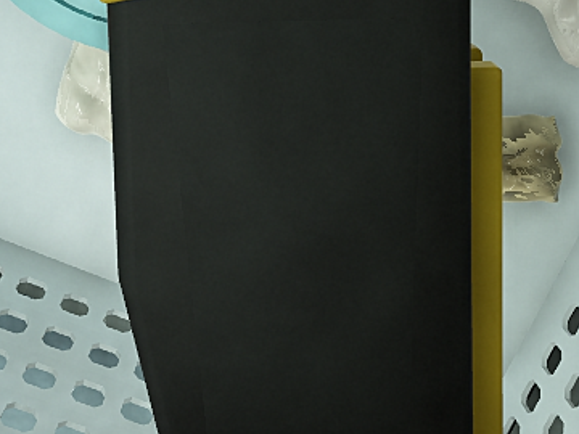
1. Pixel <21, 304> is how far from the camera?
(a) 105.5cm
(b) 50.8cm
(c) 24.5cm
c
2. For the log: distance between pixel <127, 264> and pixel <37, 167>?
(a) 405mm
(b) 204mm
b
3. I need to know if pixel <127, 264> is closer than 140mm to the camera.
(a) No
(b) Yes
b
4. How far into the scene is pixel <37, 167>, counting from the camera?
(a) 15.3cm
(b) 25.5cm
b
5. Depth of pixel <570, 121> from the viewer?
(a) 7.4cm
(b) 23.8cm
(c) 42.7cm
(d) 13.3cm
b
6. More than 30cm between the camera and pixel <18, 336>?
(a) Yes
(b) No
b
